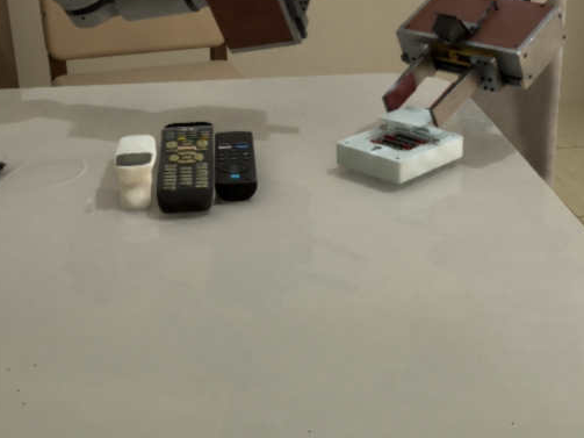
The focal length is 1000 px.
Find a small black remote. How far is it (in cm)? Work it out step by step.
Pixel: (232, 144)
Edge pixels: (214, 166), (255, 166)
Size in pixels = 255 − 214 = 41 px
True size ≈ 3.7 cm
Depth = focal length × true size ÷ size in pixels = 1000 × 3.7 ÷ 41 = 90.2 cm
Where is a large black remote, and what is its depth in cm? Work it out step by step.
Pixel: (195, 159)
Edge pixels: (158, 167), (214, 167)
Size in pixels = 214 − 158 = 56 px
True size ≈ 5.1 cm
Depth = focal length × true size ÷ size in pixels = 1000 × 5.1 ÷ 56 = 91.1 cm
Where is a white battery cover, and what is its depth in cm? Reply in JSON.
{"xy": [408, 112], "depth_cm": 98.3}
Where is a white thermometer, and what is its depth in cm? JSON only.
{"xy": [132, 181], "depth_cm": 87.0}
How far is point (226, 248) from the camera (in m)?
0.802
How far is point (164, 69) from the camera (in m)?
2.367
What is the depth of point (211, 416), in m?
0.591
